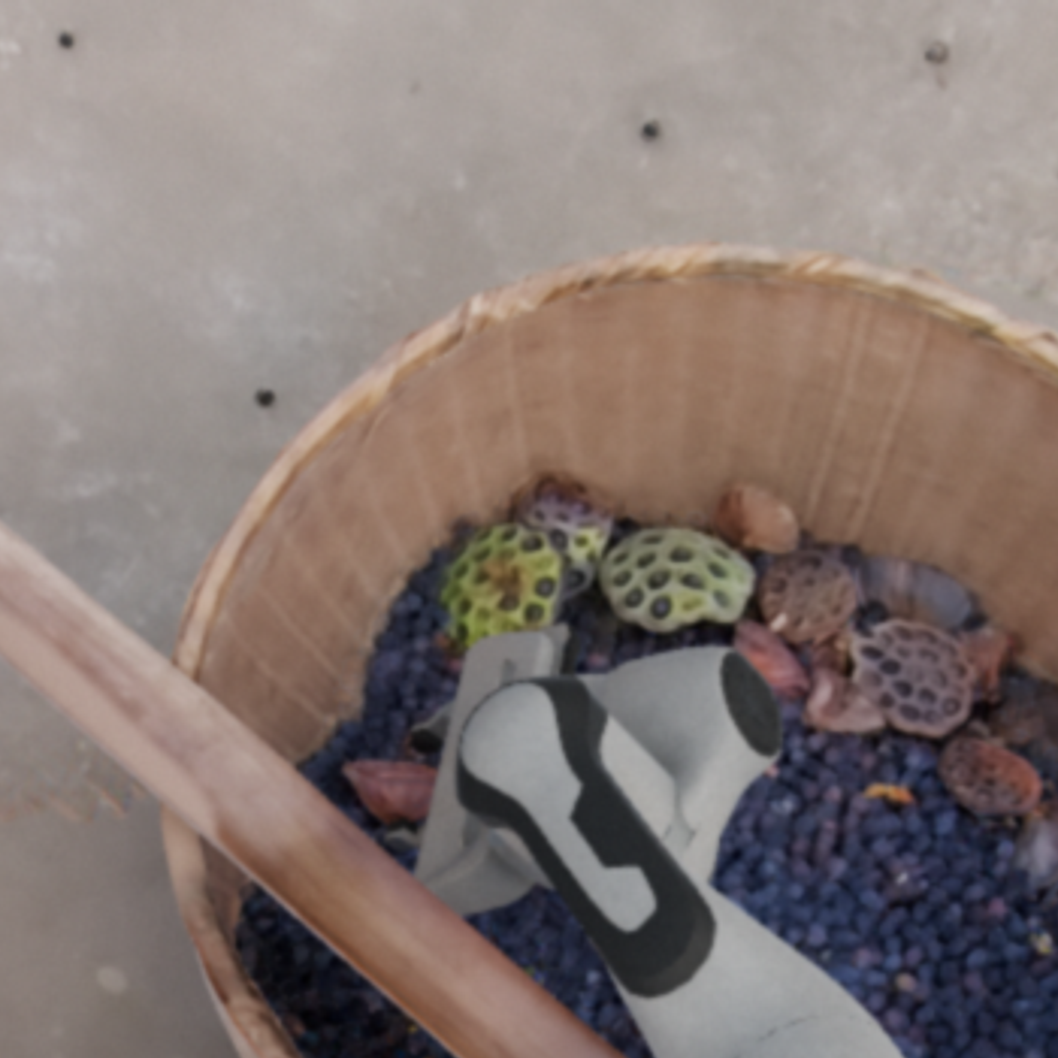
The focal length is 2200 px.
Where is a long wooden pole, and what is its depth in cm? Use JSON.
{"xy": [243, 811], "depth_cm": 125.6}
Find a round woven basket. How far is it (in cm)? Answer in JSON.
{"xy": [890, 367], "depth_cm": 151.6}
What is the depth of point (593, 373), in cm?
157.8
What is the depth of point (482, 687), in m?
1.493
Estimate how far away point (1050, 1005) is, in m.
1.478
